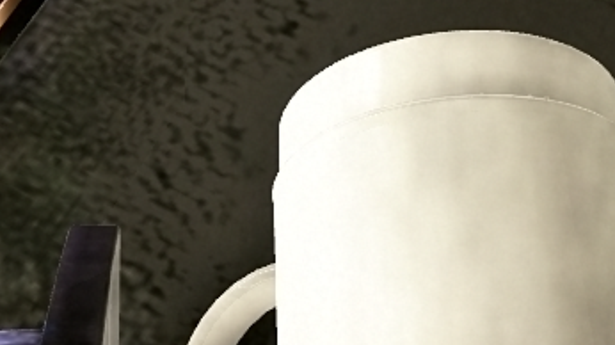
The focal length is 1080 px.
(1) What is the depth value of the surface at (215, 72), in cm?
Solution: 26.1 centimetres, roughly.
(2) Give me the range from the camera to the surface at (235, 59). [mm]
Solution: I'd say 263 millimetres.
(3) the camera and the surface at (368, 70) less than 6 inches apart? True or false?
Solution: false
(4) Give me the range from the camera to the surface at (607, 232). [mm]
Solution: Around 178 millimetres.
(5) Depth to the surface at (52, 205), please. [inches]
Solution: Close to 9.6 inches.
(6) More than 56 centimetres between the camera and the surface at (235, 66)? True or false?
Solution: false
